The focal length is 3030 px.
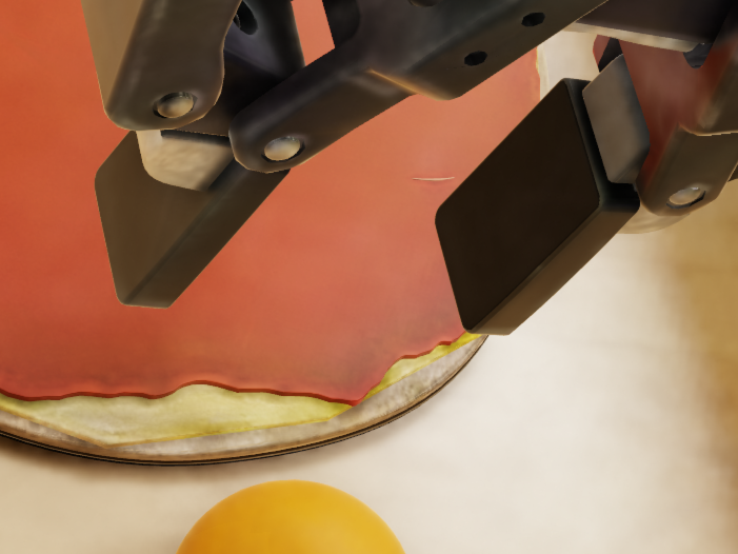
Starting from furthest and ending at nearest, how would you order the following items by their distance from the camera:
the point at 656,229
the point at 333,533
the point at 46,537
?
1. the point at 46,537
2. the point at 333,533
3. the point at 656,229

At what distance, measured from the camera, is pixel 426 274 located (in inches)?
20.94

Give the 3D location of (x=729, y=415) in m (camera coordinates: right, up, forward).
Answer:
(0.065, -0.025, 0.543)

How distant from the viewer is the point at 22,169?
0.524 metres

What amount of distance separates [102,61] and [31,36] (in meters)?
0.183

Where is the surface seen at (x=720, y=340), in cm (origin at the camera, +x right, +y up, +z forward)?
(6.4, -1.2, 55.1)

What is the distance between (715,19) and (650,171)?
34 millimetres

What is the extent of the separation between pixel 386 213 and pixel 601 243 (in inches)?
4.69

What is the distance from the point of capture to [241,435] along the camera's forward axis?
510mm

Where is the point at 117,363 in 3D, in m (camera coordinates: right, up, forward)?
(-0.042, -0.015, 0.509)

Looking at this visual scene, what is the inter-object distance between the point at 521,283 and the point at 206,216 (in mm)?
56

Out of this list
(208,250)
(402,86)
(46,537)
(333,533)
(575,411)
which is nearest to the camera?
(402,86)

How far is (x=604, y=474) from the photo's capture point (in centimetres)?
53.0

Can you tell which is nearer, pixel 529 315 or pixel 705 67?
pixel 705 67

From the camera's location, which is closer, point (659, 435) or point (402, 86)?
point (402, 86)

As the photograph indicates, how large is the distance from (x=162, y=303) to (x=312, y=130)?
47mm

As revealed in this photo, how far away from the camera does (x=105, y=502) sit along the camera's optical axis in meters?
0.503

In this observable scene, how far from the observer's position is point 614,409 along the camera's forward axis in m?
0.538

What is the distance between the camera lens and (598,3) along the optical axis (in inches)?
13.91

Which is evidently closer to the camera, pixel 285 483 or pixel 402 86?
pixel 402 86

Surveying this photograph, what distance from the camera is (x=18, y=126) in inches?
20.78

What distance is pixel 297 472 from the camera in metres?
0.515
